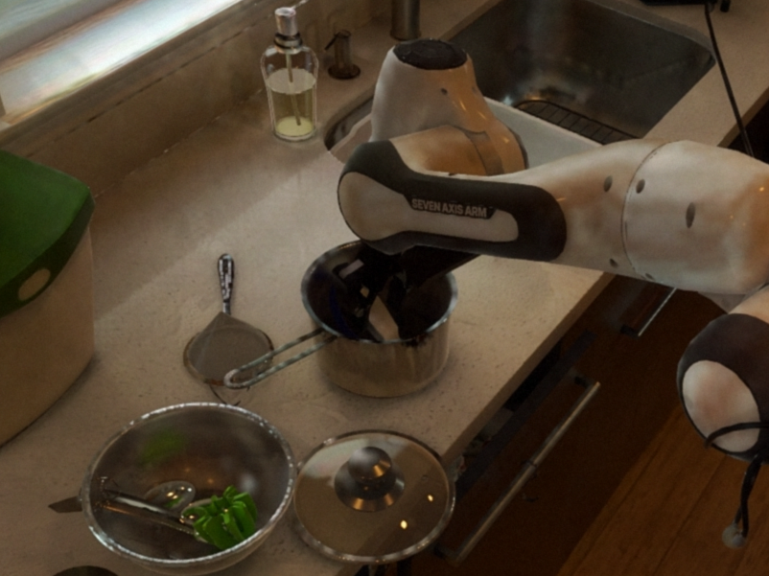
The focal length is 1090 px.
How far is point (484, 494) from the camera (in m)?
1.28
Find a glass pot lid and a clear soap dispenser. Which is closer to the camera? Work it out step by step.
Glass pot lid: pixel (374, 483), depth ~ 111.6 cm
Clear soap dispenser: pixel (282, 64), depth ~ 147.5 cm
Depths: 111.6 < 147.5
Answer: glass pot lid
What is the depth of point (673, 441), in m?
2.46
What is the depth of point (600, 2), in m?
1.97
